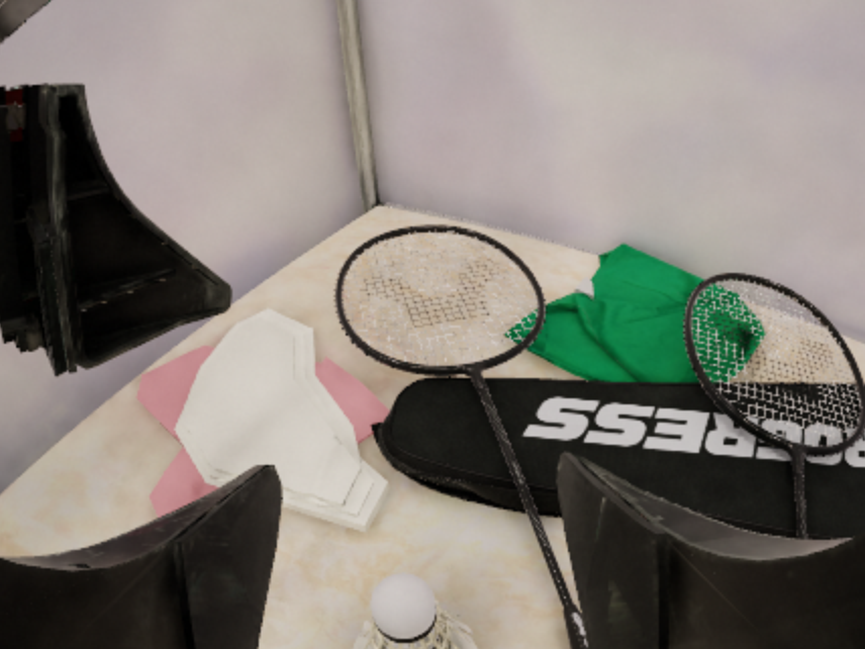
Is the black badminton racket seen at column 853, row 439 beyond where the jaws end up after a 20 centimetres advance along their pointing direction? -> No.
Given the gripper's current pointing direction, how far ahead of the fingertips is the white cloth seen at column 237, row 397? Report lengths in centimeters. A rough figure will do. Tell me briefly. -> 22 centimetres ahead.
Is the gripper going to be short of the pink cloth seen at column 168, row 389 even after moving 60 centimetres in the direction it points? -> No.
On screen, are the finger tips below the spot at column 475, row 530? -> No.
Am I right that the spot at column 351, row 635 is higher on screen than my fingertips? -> No.
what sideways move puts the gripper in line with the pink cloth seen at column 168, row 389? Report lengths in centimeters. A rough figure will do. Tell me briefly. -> Should be 25 centimetres to the left.
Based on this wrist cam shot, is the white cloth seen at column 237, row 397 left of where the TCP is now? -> Yes.
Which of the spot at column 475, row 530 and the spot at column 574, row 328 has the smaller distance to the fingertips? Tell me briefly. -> Nearer: the spot at column 475, row 530
